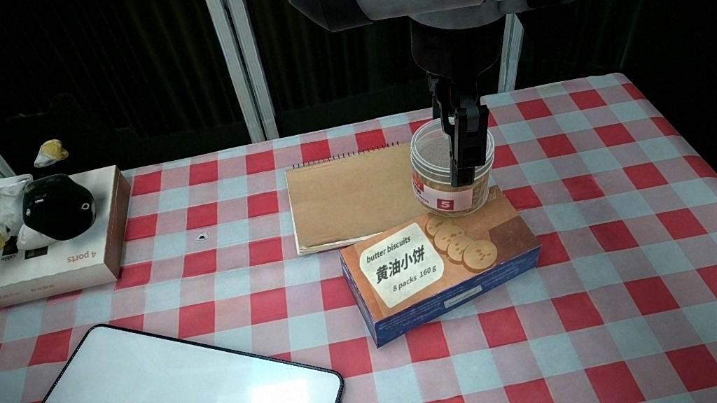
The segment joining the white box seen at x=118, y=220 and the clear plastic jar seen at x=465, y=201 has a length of 0.454 m.
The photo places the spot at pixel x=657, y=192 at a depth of 0.673 m.
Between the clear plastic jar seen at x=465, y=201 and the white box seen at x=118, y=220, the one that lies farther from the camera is the white box.
